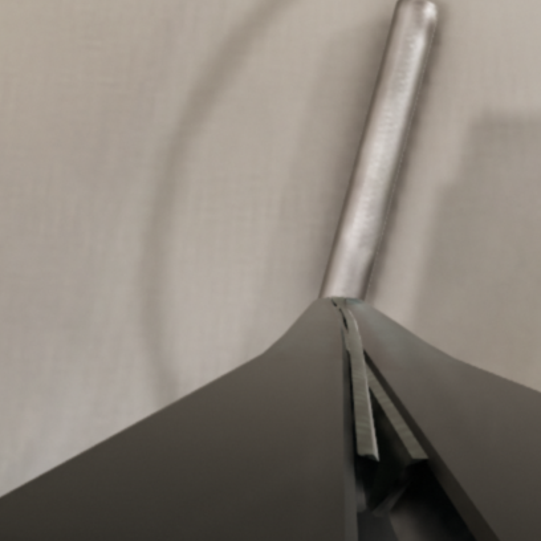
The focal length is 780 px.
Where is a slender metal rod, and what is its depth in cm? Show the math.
Pixel: (353, 231)
Opposite edges: (358, 145), (401, 157)
Span in pixels = sqrt((401 - 358)^2 + (157 - 145)^2) = 45 px
True span ≈ 1.1 cm
Distance = focal length * true span / span in pixels = 780 * 1.1 / 45 = 19.1 cm
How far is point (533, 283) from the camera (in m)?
0.188
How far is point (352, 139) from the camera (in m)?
0.194
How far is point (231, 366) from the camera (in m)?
0.185
